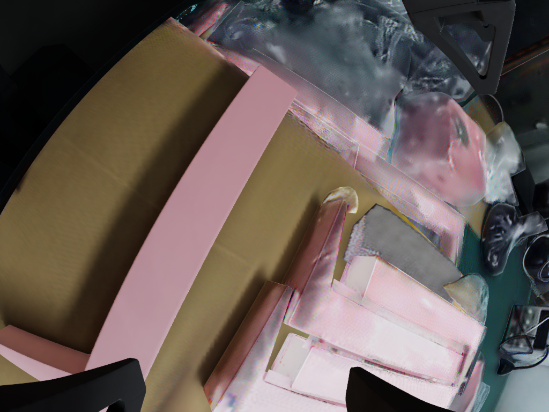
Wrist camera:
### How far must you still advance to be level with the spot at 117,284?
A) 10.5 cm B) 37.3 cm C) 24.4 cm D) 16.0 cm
A

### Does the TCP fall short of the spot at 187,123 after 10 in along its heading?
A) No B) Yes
A

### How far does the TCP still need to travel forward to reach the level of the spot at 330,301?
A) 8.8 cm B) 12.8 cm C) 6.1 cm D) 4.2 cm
B

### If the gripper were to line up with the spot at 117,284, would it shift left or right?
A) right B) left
B

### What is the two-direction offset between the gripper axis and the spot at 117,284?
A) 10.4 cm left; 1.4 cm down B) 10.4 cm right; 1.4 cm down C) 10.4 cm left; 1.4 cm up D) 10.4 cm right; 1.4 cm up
A

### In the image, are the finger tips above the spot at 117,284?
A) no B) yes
A

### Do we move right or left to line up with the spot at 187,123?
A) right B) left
B

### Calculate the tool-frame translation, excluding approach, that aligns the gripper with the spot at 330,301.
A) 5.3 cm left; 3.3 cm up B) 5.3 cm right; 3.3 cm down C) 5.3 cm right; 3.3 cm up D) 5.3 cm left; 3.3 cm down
B

